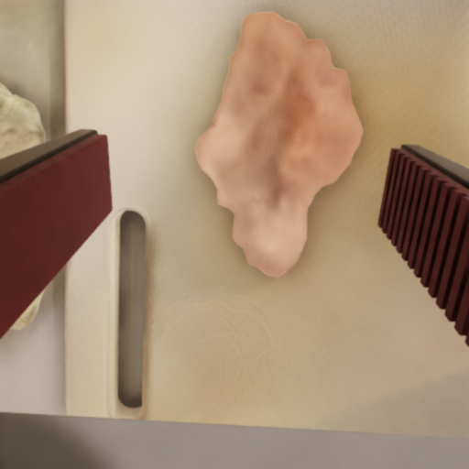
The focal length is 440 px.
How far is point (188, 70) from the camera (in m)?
0.176
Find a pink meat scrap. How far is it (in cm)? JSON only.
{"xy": [304, 142], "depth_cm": 16.7}
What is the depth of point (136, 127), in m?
0.179
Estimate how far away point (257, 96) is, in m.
0.167
